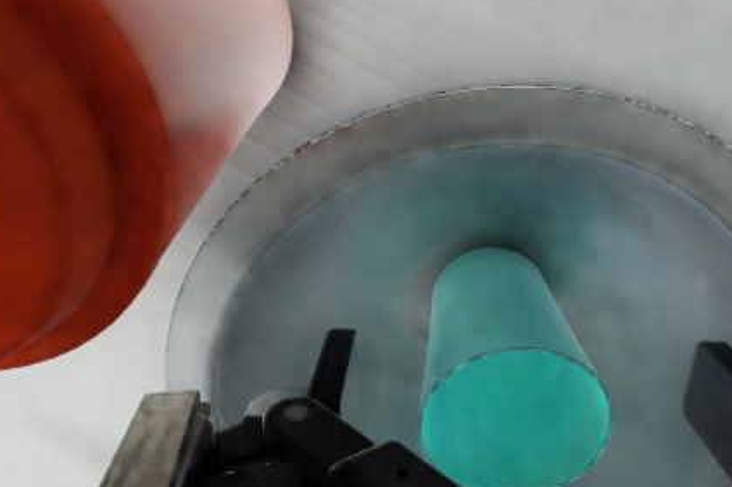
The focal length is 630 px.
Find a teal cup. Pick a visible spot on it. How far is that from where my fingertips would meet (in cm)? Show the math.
Where the fingertips would meet: at (514, 346), depth ≈ 17.3 cm
Teal cup: at (491, 366), depth ≈ 21.2 cm
Forward = object depth - fingertip depth = 21.2 - 17.3 = 3.9 cm
Right of the fingertips ≈ -0.2 cm
Down from the fingertips ≈ 0.9 cm
Total distance = √(forward² + right² + down²) = √(3.9² + (-0.2)² + 0.9²) = 4.0 cm
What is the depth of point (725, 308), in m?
0.168
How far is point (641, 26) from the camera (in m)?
0.116
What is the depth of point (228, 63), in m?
0.066
